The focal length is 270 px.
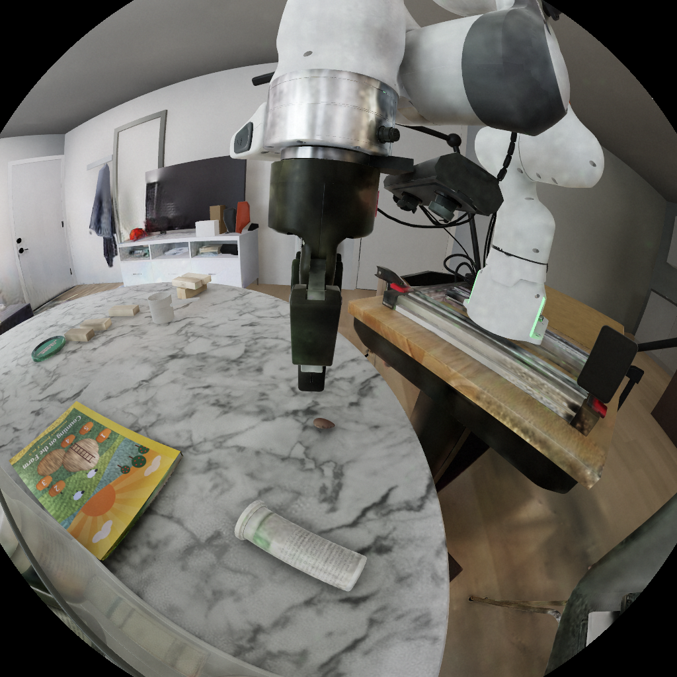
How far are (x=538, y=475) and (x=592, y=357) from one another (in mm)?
197

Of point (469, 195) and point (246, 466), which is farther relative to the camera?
point (246, 466)

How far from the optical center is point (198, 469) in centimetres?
20.3

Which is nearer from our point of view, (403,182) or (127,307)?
(403,182)

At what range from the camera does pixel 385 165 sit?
0.145 meters

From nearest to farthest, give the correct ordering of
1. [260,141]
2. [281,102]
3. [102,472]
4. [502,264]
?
[281,102], [260,141], [102,472], [502,264]

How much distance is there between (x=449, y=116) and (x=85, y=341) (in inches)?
24.19

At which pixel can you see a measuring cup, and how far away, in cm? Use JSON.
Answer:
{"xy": [161, 302], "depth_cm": 40.9}

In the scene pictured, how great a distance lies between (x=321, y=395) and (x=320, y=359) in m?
0.147

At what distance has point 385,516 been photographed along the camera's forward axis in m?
0.184

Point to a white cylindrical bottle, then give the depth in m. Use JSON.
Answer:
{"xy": [287, 542], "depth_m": 0.137}

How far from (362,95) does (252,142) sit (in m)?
0.086

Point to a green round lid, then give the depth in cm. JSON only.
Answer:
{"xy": [53, 342], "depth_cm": 32.8}

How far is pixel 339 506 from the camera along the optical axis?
0.191m

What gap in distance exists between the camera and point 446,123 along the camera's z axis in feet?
0.536

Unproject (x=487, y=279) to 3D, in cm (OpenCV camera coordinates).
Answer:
(26.5, -10.4, 42.8)

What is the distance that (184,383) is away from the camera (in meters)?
0.301

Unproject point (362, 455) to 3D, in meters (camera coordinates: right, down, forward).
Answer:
(0.023, 0.110, 0.238)

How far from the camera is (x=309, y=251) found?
154mm

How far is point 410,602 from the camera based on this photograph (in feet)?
0.390
